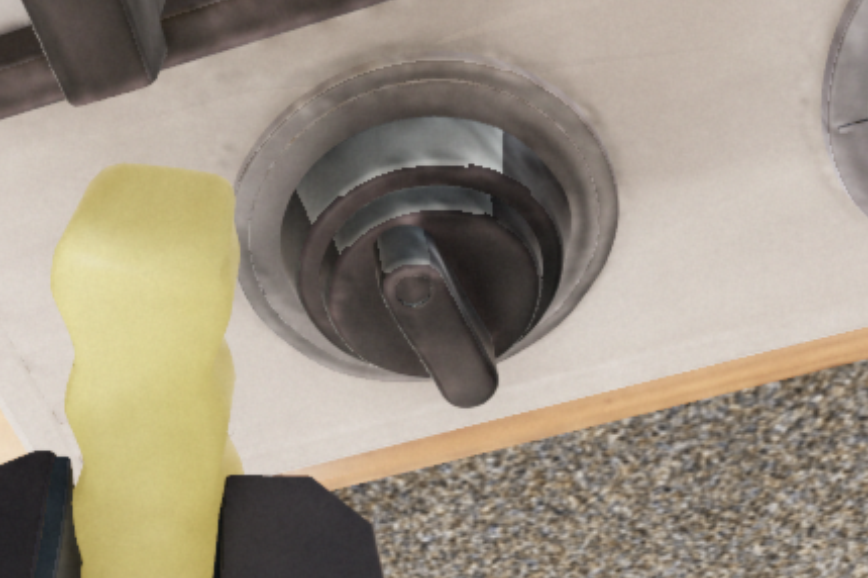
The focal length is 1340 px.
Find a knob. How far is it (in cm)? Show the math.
Position in the image: (453, 275)
Opposite edges: (301, 180), (550, 305)
Apparent size = sqrt((550 - 301)^2 + (305 - 180)^2) = 279 px
Actual size: about 3.5 cm
Distance from the camera = focal length * actual size / apparent size = 1340 * 3.5 / 279 = 16.8 cm
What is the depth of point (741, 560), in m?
1.013
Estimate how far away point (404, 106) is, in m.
0.159
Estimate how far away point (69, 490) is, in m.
0.106
